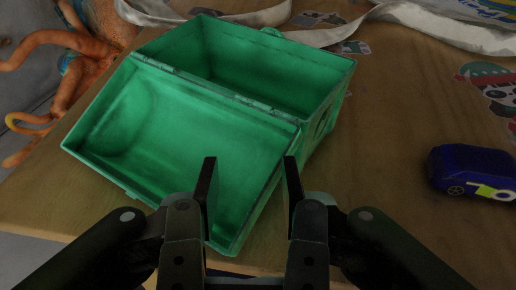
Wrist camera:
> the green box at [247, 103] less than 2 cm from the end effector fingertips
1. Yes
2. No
2. No
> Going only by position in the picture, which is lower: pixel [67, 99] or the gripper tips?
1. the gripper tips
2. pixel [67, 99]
1. the gripper tips
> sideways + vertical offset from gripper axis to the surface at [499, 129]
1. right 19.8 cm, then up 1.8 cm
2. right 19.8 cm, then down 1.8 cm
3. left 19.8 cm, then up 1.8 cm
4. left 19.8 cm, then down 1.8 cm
2. right 19.8 cm, then down 1.8 cm
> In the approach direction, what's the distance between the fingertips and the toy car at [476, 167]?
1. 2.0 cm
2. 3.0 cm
2. 3.0 cm
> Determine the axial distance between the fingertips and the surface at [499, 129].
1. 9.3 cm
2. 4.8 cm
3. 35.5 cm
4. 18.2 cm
1. 9.3 cm
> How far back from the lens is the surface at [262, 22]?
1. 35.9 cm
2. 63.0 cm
1. 35.9 cm
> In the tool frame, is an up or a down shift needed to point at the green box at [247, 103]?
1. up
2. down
1. up
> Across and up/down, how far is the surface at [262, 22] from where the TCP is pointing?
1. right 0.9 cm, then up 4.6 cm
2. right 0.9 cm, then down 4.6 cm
1. right 0.9 cm, then up 4.6 cm
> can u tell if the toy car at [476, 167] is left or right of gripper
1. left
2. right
2. right
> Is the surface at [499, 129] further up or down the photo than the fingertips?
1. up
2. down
1. up
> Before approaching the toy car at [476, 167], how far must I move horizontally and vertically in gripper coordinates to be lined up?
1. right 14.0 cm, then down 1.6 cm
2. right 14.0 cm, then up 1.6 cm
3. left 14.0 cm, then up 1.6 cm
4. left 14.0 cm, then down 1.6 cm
1. right 14.0 cm, then down 1.6 cm
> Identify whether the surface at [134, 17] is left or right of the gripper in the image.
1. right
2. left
2. left
